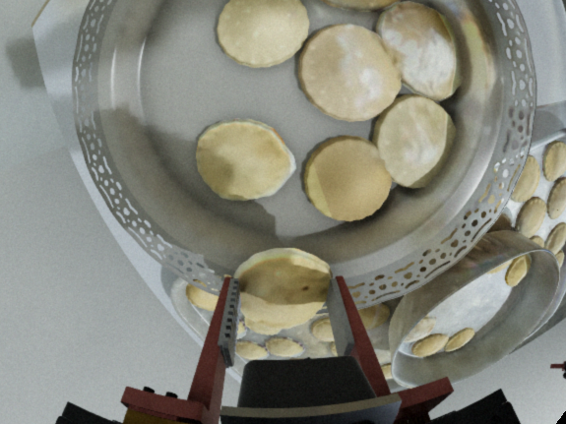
Distance from camera: which is greater, the large silver baking tray at (538, 151) or the silver serving dish at (164, 70)?
The large silver baking tray.
Need to know the nearer one: the round silver pan at (504, 305) or the yellow pastry at (279, 273).
The yellow pastry.
the depth at the surface at (373, 378)?
~2.8 in.
How far is the yellow pastry at (279, 273) from the round silver pan at (504, 305)?
~14.6 in.
Work out how far the surface at (114, 406) is from the camera's viewpoint.
~29.3 in.
What distance is the surface at (268, 296) from the camera at?
~4.7 in.
please estimate depth for the surface at (194, 146)
~5.6 in.
